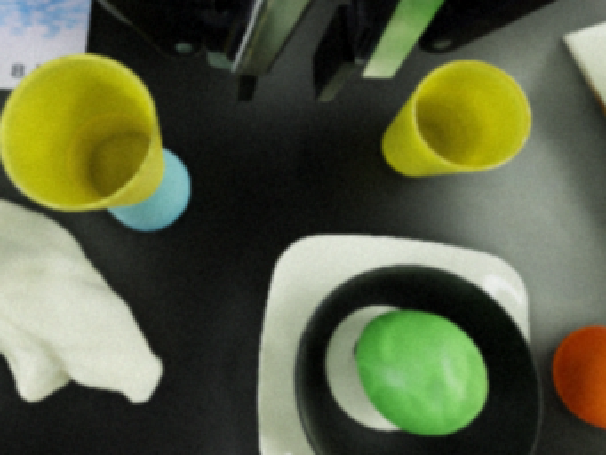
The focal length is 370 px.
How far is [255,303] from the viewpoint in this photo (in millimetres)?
328

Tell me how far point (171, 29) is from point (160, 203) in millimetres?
189

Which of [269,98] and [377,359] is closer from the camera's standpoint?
[377,359]

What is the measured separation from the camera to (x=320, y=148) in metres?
0.347

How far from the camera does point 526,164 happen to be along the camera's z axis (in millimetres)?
382

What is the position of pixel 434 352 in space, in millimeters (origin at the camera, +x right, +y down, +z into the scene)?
(75, 76, 269)

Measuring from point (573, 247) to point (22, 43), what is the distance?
53.3 centimetres

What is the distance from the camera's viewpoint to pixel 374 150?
35.6 centimetres

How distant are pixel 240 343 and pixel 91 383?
0.123 m

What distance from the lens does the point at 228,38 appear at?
108 mm

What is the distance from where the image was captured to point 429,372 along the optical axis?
26.4cm

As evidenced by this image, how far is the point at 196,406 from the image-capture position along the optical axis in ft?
1.031

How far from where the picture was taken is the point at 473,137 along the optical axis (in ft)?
1.091

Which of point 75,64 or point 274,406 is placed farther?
point 274,406

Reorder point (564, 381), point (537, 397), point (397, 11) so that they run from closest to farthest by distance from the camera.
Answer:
point (397, 11) → point (537, 397) → point (564, 381)

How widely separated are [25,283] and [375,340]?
25.0 cm

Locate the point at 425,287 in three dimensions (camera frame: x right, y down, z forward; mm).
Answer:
(88, 44, 334)
